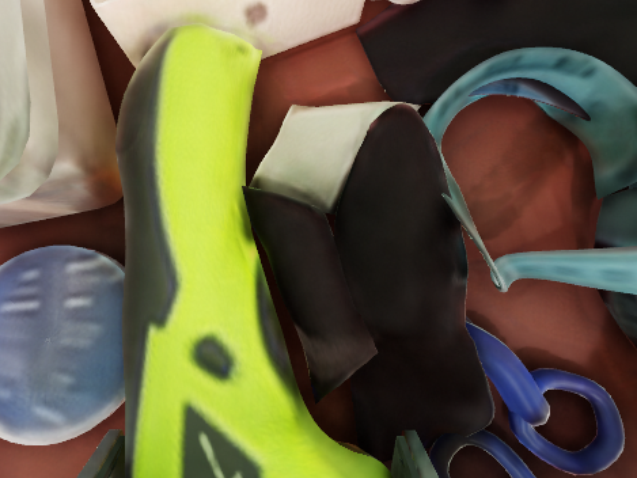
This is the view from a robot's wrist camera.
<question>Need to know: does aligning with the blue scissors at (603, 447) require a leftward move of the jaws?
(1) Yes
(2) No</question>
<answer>(2)</answer>
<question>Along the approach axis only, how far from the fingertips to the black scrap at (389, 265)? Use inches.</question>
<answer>0.7 in</answer>
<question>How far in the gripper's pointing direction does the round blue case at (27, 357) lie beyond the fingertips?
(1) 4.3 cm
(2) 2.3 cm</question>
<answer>(2)</answer>
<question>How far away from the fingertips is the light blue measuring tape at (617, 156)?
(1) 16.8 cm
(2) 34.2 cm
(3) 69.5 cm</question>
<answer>(1)</answer>
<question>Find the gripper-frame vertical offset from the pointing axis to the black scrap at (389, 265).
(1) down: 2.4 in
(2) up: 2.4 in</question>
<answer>(2)</answer>
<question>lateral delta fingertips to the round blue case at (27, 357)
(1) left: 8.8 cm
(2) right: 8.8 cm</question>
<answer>(1)</answer>
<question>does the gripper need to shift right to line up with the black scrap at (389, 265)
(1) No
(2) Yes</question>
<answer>(2)</answer>
